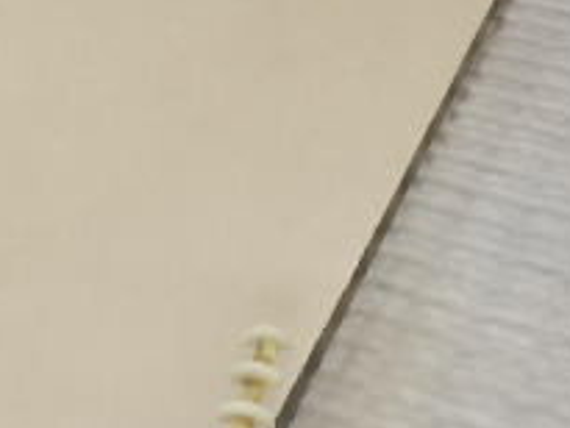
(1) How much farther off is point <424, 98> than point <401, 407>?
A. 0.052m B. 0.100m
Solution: A. 0.052m
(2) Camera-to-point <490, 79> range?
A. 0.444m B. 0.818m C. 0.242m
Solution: C. 0.242m
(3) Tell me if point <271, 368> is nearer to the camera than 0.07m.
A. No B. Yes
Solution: A. No
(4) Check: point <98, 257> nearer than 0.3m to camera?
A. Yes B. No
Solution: A. Yes
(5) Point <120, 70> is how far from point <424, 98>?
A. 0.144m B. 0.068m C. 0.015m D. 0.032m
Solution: B. 0.068m
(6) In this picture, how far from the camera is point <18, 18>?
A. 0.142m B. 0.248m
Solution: B. 0.248m
